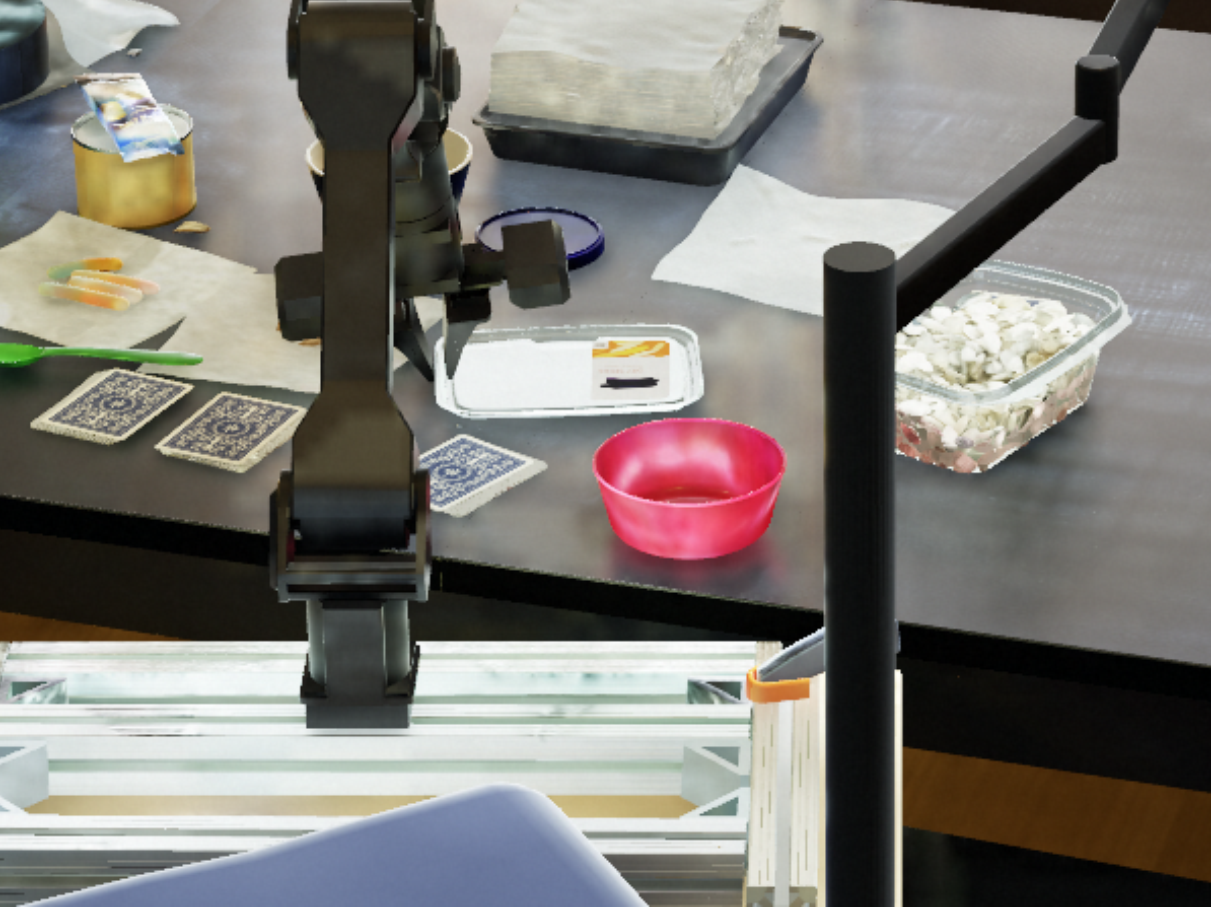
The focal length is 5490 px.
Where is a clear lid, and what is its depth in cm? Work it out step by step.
Pixel: (497, 388)
Edges: (436, 375), (701, 366)
Apparent size = √((701 - 436)² + (375 - 366)²) = 265 px
Actual size ≈ 17.3 cm
Distance = focal length · actual size / apparent size = 5490 · 17.3 / 265 = 358.4 cm
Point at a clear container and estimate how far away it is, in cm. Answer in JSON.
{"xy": [966, 414], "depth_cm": 341.5}
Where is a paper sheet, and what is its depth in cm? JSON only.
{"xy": [193, 274], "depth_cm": 372.7}
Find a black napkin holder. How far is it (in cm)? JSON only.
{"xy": [660, 153], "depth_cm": 384.5}
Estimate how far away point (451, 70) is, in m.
3.39
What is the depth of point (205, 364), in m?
3.60
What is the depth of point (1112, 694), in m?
3.28
